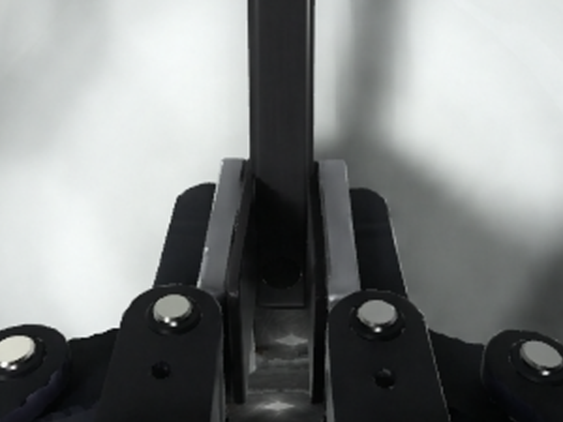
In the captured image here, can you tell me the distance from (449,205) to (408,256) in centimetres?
1.5

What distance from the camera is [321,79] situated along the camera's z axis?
147 mm

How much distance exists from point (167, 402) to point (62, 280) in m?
0.10

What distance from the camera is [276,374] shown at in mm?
148

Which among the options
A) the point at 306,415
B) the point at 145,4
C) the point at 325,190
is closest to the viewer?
the point at 325,190

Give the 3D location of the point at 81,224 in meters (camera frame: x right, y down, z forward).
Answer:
(-0.046, 0.003, 0.159)

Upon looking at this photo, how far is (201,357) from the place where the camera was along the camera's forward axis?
0.08 metres

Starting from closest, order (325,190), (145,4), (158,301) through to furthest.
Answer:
(158,301) < (325,190) < (145,4)

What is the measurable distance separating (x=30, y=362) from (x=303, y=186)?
5.4cm

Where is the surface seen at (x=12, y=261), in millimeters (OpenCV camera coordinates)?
(-62, 12, 159)

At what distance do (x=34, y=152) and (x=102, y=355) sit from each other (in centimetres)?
7.8

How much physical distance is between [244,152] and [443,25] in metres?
0.05

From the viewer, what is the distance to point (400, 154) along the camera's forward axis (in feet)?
0.50

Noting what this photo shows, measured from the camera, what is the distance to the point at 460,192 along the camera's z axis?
0.508 ft

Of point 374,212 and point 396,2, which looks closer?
point 374,212

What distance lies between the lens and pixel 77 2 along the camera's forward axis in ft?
0.44

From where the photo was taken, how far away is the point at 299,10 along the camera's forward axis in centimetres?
10.1

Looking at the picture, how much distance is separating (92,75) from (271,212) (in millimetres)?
56

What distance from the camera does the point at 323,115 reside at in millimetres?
149

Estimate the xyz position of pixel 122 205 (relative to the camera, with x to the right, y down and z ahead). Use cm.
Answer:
(-3.6, -0.1, 15.7)

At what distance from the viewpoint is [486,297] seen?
164 millimetres

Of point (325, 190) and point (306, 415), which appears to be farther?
point (306, 415)

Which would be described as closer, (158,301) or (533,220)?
(158,301)
